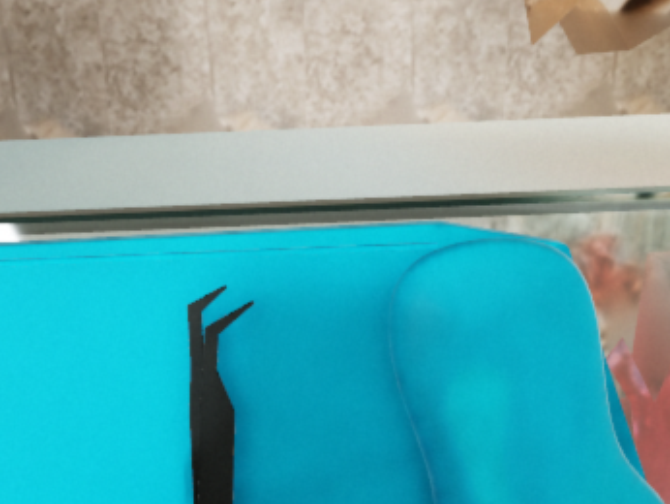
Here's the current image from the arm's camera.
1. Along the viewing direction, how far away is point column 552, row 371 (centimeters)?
17.4 cm
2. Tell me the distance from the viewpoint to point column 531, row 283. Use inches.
6.7 in
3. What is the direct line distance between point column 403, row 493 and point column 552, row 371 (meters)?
0.050 m
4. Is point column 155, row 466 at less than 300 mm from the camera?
Yes
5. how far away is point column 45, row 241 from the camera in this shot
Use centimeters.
16.3 cm
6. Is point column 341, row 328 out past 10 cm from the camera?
Yes
